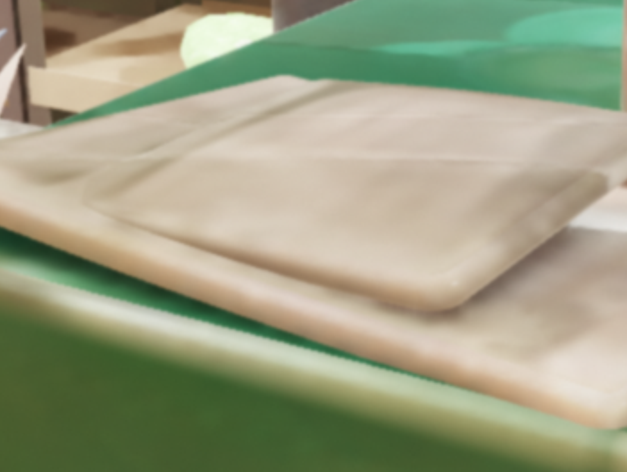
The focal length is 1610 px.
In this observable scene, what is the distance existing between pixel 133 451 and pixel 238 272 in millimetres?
40

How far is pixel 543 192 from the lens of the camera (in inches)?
11.36

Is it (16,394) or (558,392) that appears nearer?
(558,392)

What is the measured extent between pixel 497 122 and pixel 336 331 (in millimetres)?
83

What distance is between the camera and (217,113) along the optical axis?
36.1 centimetres

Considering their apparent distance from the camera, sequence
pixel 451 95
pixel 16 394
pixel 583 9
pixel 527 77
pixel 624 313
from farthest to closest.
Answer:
pixel 583 9 → pixel 527 77 → pixel 451 95 → pixel 16 394 → pixel 624 313

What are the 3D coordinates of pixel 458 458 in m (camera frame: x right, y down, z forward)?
(0.022, 0.034, 0.248)

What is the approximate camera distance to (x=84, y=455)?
0.968ft

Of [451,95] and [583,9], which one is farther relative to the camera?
[583,9]

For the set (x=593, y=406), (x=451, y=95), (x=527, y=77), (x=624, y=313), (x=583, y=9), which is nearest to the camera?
(x=593, y=406)

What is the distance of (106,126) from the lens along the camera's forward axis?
1.138 feet

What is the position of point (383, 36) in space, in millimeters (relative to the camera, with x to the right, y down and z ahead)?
(19, -55, 444)

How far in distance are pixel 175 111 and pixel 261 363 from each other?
11.1cm

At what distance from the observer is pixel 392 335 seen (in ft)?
0.833

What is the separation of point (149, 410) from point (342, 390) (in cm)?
4.2

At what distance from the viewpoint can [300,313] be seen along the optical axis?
0.263 meters

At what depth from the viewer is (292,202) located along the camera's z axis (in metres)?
0.291

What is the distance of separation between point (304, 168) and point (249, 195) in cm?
1.6

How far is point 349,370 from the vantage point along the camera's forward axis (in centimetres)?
25.6

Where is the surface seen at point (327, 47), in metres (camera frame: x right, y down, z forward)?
(0.004, -0.051, 0.434)

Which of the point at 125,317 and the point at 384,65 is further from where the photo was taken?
the point at 384,65

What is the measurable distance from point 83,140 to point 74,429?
0.069 m

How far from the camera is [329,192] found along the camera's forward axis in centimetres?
29.4
